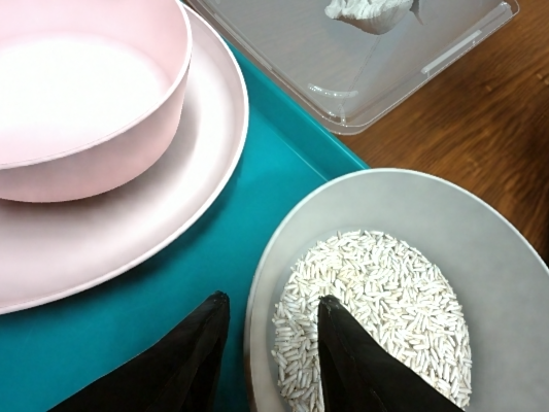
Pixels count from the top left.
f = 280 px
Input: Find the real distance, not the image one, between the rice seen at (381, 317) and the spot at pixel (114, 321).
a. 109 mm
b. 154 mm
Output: a. 109 mm
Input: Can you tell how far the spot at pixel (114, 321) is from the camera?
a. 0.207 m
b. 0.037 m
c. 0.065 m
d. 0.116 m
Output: d. 0.116 m
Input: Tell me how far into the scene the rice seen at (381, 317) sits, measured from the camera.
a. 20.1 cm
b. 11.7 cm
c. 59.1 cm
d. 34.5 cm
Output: b. 11.7 cm
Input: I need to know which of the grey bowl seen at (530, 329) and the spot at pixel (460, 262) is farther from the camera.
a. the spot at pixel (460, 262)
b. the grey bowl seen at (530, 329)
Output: a. the spot at pixel (460, 262)
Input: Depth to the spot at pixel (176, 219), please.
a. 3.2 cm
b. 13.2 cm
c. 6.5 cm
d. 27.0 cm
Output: b. 13.2 cm
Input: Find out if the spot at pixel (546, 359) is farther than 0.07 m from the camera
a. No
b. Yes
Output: b. Yes
